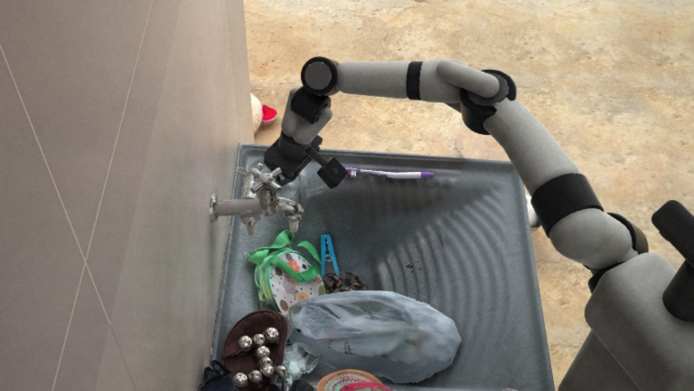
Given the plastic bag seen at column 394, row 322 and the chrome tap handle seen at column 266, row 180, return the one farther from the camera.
plastic bag
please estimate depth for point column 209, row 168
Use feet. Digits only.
4.2
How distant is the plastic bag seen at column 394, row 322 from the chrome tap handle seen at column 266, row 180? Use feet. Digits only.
1.2
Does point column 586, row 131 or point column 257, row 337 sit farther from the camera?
point column 586, row 131
